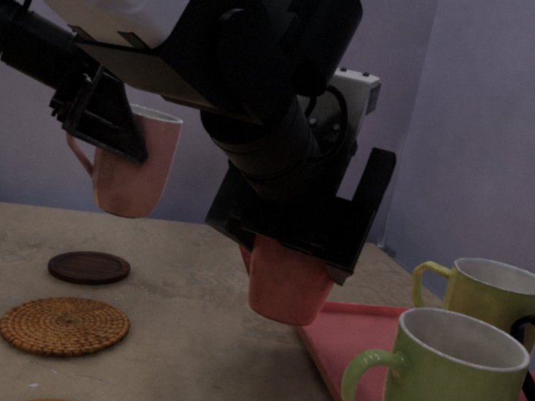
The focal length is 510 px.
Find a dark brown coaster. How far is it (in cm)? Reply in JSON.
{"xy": [90, 270], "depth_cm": 58.2}
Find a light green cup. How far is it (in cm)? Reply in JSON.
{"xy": [436, 363], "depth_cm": 30.3}
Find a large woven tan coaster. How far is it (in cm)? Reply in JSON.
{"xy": [53, 334], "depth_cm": 43.9}
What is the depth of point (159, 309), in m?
0.534
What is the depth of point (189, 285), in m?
0.609
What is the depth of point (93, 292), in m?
0.547
